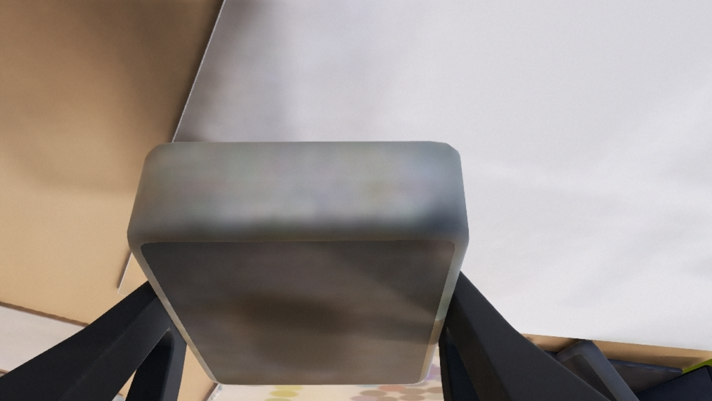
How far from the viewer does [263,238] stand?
99 mm

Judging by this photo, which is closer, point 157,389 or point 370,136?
point 157,389

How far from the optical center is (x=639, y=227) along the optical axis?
19.9 centimetres

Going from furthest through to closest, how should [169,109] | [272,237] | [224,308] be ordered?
[169,109] > [224,308] > [272,237]

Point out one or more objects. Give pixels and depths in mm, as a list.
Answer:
- small flat box (366, 237): 99 mm

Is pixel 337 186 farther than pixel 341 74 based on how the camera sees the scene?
No

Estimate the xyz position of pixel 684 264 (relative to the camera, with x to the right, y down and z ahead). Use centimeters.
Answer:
(11.9, 2.3, 22.2)

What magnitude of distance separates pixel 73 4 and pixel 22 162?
62 mm

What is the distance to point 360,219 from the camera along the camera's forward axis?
98mm

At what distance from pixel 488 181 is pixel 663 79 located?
5.2 centimetres

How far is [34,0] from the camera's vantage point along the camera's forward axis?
124 millimetres

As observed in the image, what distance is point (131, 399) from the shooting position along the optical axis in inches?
4.79

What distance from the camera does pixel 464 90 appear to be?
145mm

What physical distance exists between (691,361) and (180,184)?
311 millimetres

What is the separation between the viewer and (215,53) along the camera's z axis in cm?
13.3

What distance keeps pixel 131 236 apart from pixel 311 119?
64 millimetres

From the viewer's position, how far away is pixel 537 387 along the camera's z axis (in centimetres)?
8.5

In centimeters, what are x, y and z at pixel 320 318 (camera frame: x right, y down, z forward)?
(-0.7, 2.4, 12.5)
